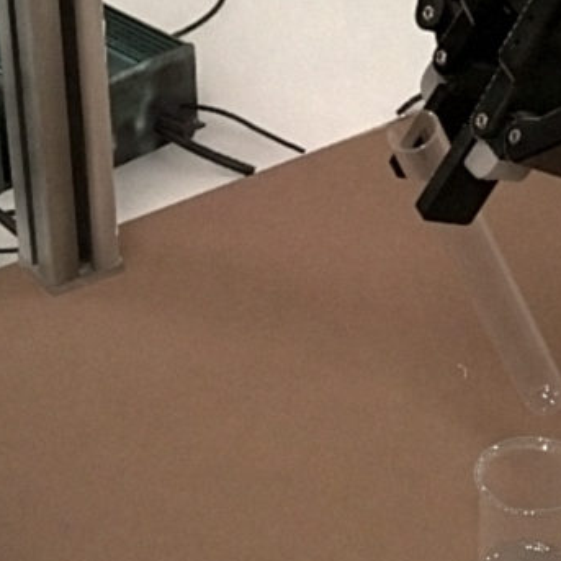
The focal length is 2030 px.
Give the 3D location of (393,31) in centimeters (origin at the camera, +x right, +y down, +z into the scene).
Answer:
(7.3, -16.1, 131.2)

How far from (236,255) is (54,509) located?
223 millimetres

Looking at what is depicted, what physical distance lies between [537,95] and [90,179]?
16.72 inches

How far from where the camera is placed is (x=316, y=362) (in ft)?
3.285

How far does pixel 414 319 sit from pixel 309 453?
0.121 metres

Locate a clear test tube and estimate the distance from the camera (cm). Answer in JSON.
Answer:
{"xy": [532, 355], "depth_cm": 76.4}

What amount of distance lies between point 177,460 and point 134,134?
0.943 feet

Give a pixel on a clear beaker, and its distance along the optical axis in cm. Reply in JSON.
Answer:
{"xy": [514, 519], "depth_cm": 81.9}

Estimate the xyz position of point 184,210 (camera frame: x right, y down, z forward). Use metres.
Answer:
(-0.054, -0.039, 1.125)

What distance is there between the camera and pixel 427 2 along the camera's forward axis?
0.681m

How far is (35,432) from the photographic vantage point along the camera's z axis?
3.144 ft

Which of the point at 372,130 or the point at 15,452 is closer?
the point at 15,452

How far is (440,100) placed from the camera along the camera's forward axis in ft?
2.217

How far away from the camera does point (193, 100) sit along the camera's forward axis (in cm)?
119.1

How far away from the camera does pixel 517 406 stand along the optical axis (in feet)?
3.175

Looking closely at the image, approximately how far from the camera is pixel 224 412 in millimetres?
968

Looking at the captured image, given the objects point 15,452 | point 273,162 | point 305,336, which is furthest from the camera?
point 273,162

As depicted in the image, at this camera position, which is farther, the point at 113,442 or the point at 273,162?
the point at 273,162

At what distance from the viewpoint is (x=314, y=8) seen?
1343 millimetres
